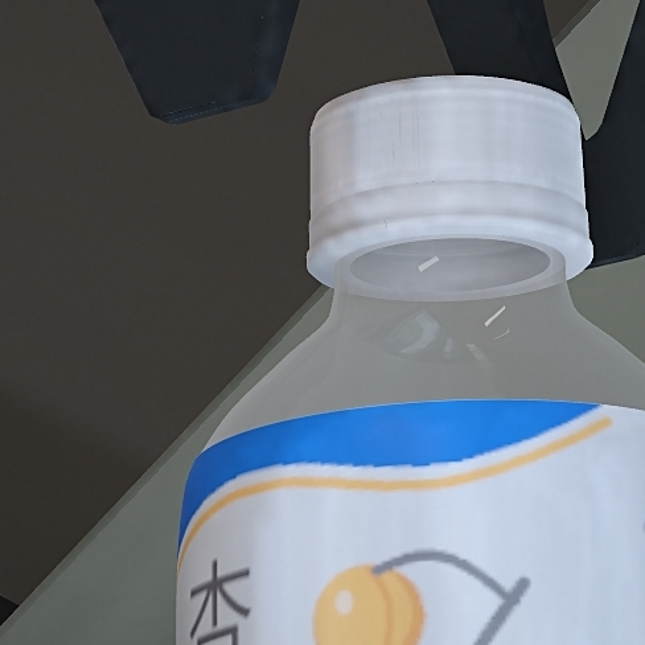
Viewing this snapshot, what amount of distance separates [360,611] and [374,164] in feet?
0.179

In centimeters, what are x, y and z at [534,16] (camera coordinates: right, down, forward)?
(2.5, -3.6, 59.2)

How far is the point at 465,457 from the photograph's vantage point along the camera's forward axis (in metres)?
0.510

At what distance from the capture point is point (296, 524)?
51.3 centimetres

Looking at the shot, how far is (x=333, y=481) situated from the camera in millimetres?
512

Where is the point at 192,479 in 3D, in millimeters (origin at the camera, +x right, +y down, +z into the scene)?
(-14, 17, 532)

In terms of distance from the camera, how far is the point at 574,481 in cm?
51.1

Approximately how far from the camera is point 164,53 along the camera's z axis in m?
0.516

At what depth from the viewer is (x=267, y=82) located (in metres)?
0.511

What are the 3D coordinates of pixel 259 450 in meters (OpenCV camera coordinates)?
(-0.007, 0.013, 0.520)

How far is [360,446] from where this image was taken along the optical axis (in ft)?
1.682

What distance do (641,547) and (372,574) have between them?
2.8cm

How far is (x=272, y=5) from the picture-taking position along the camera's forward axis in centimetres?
51.0

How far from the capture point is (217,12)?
513 mm
